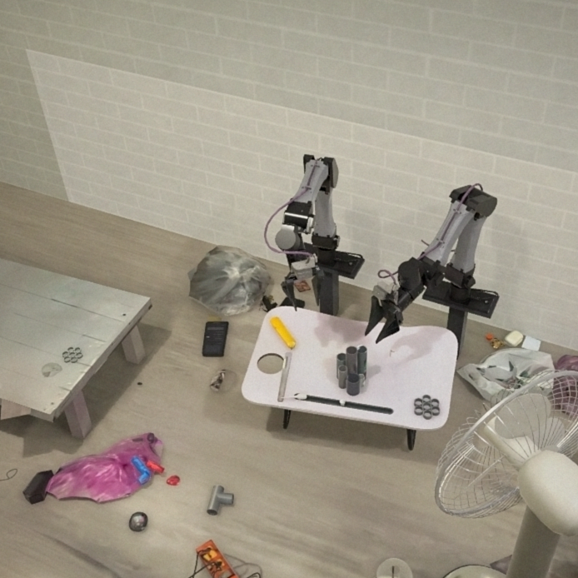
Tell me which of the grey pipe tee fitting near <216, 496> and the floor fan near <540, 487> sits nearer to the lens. floor fan
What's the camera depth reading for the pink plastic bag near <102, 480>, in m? 2.57
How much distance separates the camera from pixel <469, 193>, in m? 2.48
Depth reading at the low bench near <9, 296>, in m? 2.84
